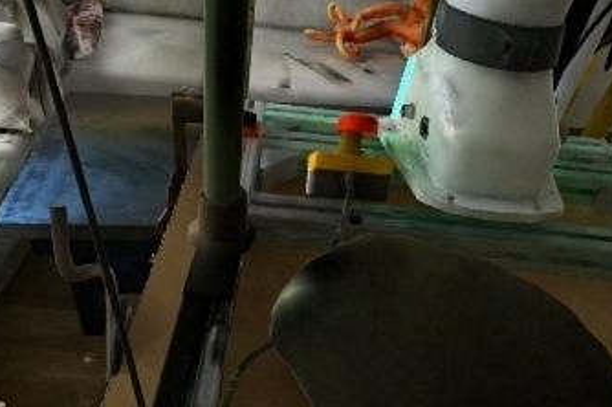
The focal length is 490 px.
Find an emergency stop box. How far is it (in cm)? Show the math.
Location: (376, 176)
Endpoints: (313, 152), (393, 159)
Apparent size = √((393 - 313)² + (159 - 152)²) = 80 px
Actual size ≈ 7.8 cm
Distance from the camera = focal length · actual size / apparent size = 490 · 7.8 / 80 = 47.8 cm
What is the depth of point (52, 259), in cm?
146.0
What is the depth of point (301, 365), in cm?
29.4
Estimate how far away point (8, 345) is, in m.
1.218
